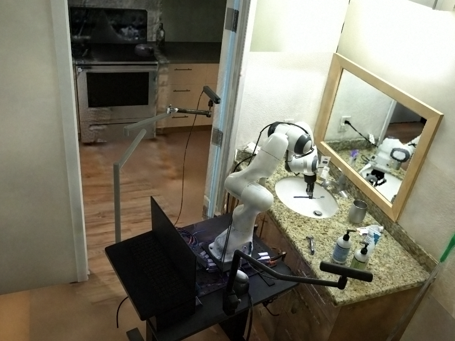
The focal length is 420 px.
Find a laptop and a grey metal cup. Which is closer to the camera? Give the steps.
Laptop: at (157, 285), depth: about 172.7 cm
Grey metal cup: at (358, 212), depth: about 224.7 cm
Depths: 172.7 < 224.7
Closer: laptop
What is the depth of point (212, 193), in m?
3.092
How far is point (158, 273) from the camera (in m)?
1.775
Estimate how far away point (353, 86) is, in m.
2.445
